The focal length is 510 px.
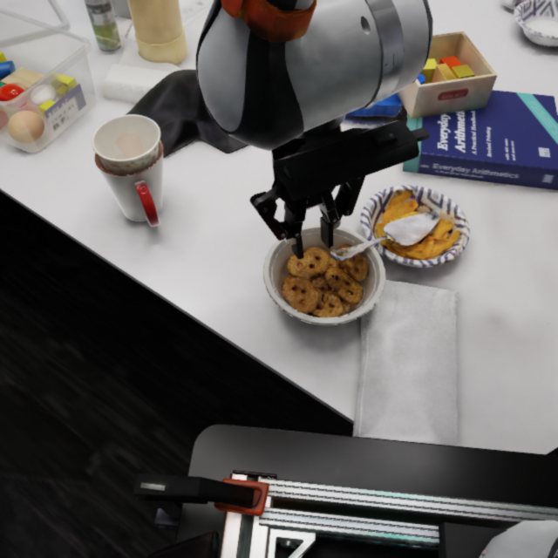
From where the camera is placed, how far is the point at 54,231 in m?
1.75

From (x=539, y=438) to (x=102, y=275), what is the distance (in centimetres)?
138.3

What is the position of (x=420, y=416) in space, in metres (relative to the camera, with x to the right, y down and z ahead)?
(0.161, 0.156, 0.578)

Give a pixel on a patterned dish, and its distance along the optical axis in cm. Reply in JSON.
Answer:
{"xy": [426, 196], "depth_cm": 75.0}

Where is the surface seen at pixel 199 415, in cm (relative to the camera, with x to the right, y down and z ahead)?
(-21.6, 37.0, 137.5)

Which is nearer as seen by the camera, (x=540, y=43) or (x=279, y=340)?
(x=279, y=340)

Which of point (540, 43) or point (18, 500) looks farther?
point (18, 500)

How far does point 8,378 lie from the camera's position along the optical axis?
1439 millimetres

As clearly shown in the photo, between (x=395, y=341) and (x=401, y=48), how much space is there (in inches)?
14.52

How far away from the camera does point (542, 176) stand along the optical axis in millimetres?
777

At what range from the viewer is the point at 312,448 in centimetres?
48.2

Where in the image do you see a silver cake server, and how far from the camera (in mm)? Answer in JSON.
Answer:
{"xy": [414, 229], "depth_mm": 716}

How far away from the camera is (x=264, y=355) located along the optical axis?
2.093 ft

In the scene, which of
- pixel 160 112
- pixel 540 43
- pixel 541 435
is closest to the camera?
pixel 541 435

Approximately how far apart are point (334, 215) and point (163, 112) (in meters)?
0.41

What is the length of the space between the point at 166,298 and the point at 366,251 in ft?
0.90

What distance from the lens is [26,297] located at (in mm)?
1593

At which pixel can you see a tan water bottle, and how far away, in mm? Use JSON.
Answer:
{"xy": [159, 36], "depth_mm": 932}

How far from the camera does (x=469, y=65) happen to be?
2.828ft

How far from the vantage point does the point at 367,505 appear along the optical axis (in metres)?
0.42

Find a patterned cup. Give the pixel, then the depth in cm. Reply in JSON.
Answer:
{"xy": [100, 144], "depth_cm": 69.0}
